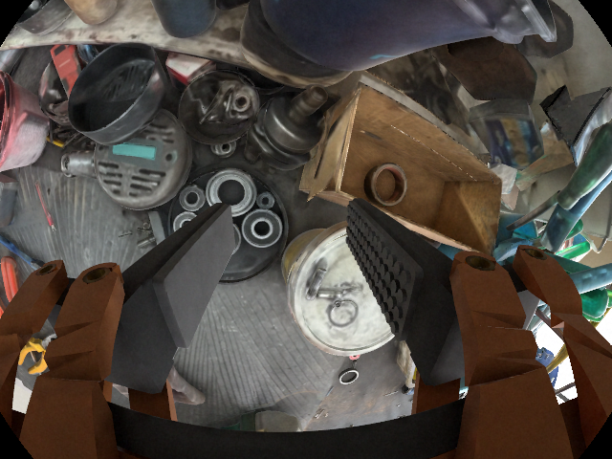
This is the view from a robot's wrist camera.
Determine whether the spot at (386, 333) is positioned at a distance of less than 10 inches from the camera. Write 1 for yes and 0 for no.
1
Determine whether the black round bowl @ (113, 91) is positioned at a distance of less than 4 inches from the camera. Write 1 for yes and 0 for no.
0
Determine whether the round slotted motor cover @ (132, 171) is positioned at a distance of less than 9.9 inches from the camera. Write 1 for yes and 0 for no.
1
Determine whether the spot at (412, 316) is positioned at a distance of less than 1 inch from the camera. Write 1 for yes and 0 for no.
0
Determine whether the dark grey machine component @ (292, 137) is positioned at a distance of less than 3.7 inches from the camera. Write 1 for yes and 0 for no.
0
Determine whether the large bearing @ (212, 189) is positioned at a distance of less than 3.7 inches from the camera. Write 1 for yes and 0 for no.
0
